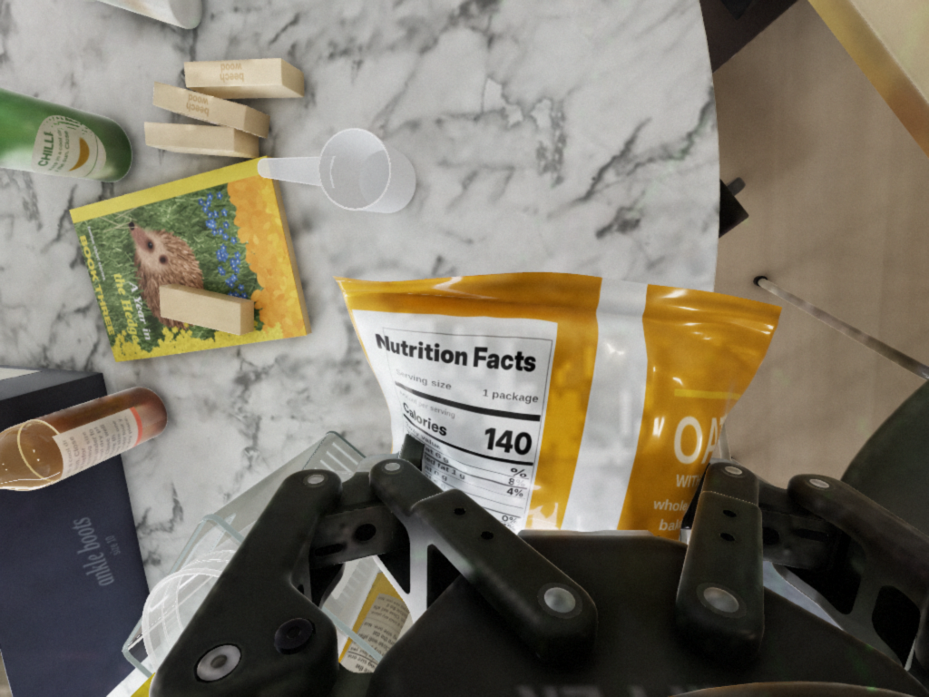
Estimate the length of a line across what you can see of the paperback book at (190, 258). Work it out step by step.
True size ≈ 13.0 cm
Edge pixels: (170, 182), (215, 348)
Apparent size = √((215 - 170)² + (348 - 182)²) = 172 px
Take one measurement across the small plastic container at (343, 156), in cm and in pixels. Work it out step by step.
True size ≈ 4.3 cm
Edge pixels: (328, 197), (355, 128)
Apparent size = √((355 - 328)² + (197 - 128)²) = 74 px
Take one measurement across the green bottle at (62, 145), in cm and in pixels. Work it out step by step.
True size ≈ 4.9 cm
Edge pixels: (58, 175), (68, 106)
Apparent size = √((68 - 58)² + (175 - 106)²) = 70 px
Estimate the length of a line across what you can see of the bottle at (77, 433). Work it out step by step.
True size ≈ 4.8 cm
Edge pixels: (69, 407), (89, 467)
Apparent size = √((89 - 69)² + (467 - 407)²) = 63 px
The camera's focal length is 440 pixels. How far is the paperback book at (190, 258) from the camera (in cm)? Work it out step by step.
Depth = focal length × true size / apparent size = 440 × 13.0 / 172 = 33.3 cm
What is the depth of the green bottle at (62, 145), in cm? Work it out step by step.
Depth = focal length × true size / apparent size = 440 × 4.9 / 70 = 30.8 cm
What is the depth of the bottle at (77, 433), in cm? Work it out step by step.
Depth = focal length × true size / apparent size = 440 × 4.8 / 63 = 33.5 cm
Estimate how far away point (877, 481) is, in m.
0.518
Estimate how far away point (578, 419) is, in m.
0.115
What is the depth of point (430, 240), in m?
0.303
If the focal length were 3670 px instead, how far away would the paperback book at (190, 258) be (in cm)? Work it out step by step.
Depth = focal length × true size / apparent size = 3670 × 13.0 / 172 = 277.4 cm
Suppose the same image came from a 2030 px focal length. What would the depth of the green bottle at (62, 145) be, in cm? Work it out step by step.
Depth = focal length × true size / apparent size = 2030 × 4.9 / 70 = 142.1 cm
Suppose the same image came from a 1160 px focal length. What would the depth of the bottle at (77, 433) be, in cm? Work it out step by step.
Depth = focal length × true size / apparent size = 1160 × 4.8 / 63 = 88.4 cm
